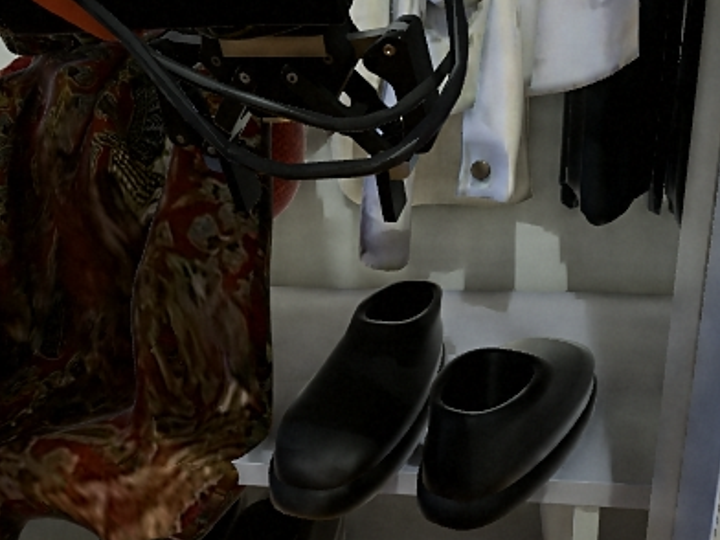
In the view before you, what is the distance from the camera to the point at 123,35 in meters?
0.234

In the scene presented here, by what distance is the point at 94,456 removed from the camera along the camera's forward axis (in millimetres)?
497

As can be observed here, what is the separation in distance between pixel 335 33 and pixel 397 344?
10.09 inches

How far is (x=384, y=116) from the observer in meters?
0.235

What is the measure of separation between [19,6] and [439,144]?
536 millimetres

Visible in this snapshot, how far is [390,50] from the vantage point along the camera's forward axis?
323mm

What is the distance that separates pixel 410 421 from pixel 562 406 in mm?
102

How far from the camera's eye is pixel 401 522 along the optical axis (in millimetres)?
754

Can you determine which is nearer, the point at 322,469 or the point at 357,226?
the point at 322,469

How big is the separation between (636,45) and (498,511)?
35.8 centimetres

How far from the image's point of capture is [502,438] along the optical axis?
41.1 centimetres

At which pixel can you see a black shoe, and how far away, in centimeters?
(329, 441), 44.0 centimeters

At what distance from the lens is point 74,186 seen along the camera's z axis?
0.544 metres

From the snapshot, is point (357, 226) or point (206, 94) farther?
point (357, 226)

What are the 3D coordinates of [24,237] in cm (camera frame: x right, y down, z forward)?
(-26.4, -2.5, 56.7)

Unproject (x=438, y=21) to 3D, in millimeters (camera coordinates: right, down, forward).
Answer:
(63, -200, 590)

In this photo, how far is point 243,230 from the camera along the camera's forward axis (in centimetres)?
50.9

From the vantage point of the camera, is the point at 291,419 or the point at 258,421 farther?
the point at 258,421
